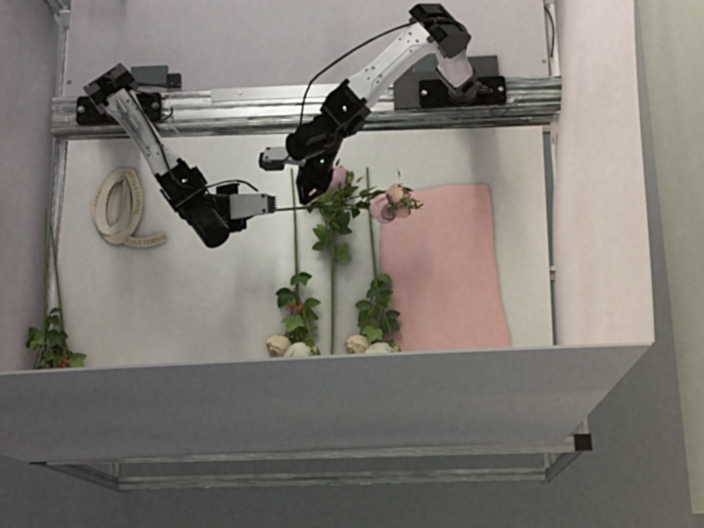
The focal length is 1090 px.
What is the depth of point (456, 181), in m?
2.472
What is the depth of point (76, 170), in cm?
254.0
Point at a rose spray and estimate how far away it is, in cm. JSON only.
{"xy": [385, 209], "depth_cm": 221.4}
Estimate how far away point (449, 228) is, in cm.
243.6
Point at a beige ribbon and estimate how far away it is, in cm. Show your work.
Position in the image: (130, 191)
Endpoints: (107, 178), (138, 247)
Span in the image = sqrt((138 - 107)^2 + (247 - 178)^2) = 76 px
Real span: about 18.3 cm
Depth = focal length * real span / span in the image = 1090 * 18.3 / 76 = 262.5 cm
